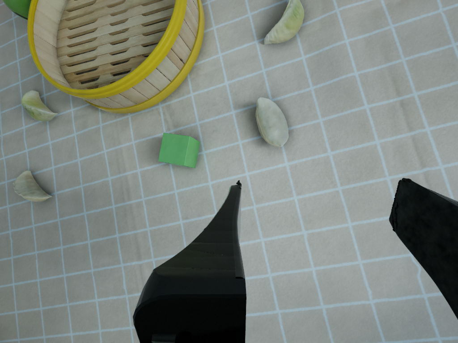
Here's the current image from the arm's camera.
how much further forward from the jaw tips to the white dumpling seen at (276, 123)
Give it in millimetres. Reply in plain English.
=> 165 millimetres forward.
how much further forward from the jaw tips to the yellow rimmed bamboo steamer basket seen at (139, 88)
Give it in millimetres. Reply in plain English.
=> 200 millimetres forward.
how much further forward from the jaw tips to the green dumpling seen at (286, 29)
Give it in millimetres. Reply in plain English.
=> 221 millimetres forward.
how much further forward from the jaw tips to the green cube block
Give it in millimetres. Reply in plain English.
=> 157 millimetres forward.
how much further forward from the jaw tips to the spot at pixel (392, 90)
Give it in millimetres. Reply in plain English.
=> 170 millimetres forward.
how much further forward from the jaw tips to the spot at pixel (289, 330)
Give it in millimetres. Reply in plain English.
=> 53 millimetres forward.
left or right of the jaws: the yellow rimmed bamboo steamer basket seen at (139, 88)
Reply in plain English.
=> For the yellow rimmed bamboo steamer basket seen at (139, 88), it's left.
